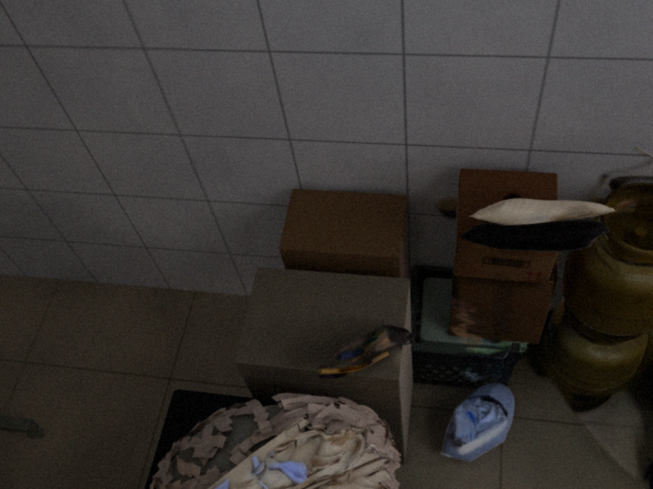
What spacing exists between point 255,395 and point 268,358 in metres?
0.24

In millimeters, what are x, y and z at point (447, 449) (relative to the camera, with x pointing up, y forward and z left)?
(-669, 2310, -395)

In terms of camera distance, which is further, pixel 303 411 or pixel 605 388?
pixel 605 388

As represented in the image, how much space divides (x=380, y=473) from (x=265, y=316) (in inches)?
20.95

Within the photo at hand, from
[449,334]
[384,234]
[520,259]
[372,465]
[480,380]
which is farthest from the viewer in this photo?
[480,380]

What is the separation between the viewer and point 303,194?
7.007 feet

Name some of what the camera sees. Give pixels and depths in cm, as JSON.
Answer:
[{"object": "cream strip", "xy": [340, 468], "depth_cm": 158.7}, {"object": "pale blue plastic bag", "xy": [479, 417], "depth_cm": 225.0}]

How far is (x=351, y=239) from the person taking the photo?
6.649ft

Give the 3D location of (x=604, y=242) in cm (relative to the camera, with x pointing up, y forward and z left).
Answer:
(0.7, 194.5, -76.1)

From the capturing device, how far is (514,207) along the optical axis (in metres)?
1.67

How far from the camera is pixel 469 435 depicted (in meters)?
2.26

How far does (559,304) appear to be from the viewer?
237.0cm

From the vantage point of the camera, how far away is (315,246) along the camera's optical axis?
2027 mm

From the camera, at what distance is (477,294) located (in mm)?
2044

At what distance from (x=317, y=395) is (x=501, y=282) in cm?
60.0

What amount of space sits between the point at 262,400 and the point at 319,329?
0.30 meters

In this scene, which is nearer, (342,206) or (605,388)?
(342,206)

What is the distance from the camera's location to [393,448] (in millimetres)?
1813
